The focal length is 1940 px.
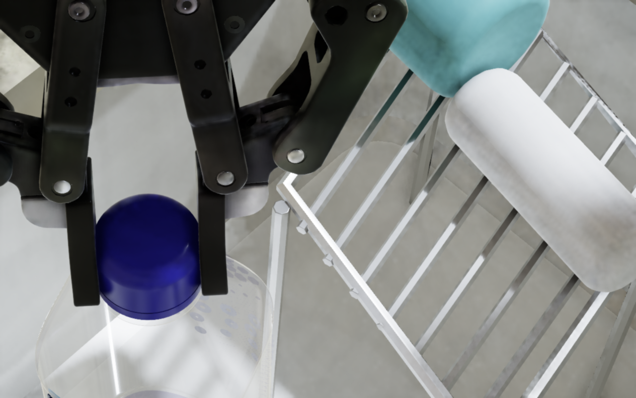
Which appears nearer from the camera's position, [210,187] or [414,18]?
[210,187]

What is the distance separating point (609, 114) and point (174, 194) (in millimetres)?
201

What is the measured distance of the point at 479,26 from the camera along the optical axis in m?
0.61

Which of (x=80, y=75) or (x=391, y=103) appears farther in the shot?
(x=391, y=103)

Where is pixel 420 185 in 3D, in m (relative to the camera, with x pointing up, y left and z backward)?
(0.006, -0.044, -0.825)

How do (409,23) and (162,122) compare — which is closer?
(409,23)

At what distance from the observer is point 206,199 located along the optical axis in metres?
0.51

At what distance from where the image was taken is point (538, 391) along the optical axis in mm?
596

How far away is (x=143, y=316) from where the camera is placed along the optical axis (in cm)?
53.4

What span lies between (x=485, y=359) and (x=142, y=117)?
19.2cm

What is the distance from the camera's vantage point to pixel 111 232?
0.53m

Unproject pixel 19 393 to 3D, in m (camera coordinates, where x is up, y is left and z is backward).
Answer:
(-0.078, 0.119, -0.773)

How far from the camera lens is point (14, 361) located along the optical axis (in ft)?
2.50

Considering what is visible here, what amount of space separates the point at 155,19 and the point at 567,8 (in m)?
0.28

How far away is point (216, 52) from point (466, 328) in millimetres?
358

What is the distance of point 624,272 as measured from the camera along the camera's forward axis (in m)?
0.60

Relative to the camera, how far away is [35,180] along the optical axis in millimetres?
507

